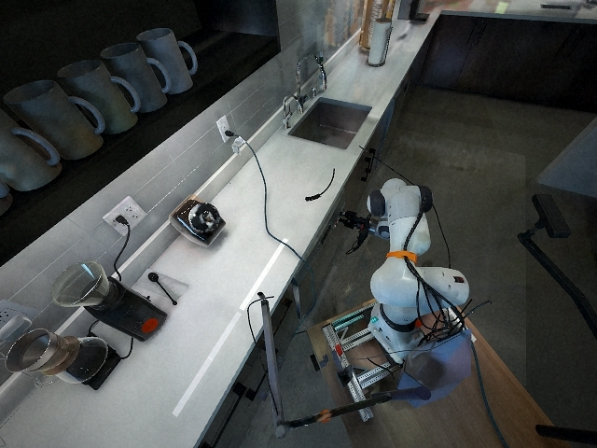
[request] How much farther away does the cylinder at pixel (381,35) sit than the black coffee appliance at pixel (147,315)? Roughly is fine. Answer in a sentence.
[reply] It's 1.07m deeper.
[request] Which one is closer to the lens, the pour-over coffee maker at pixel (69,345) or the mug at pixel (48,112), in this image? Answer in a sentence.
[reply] The mug is nearer the lens.
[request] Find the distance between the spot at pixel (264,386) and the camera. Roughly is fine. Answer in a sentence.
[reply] The spot at pixel (264,386) sits about 1.35m away.
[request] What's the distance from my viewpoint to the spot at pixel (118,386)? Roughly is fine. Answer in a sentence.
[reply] The camera is 0.82m from the spot at pixel (118,386).
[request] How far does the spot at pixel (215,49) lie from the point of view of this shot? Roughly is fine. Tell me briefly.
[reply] About 0.78m.
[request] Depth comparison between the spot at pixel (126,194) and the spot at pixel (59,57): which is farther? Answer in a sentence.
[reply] The spot at pixel (126,194) is deeper.
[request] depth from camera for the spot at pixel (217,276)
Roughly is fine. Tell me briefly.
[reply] 1.03m.
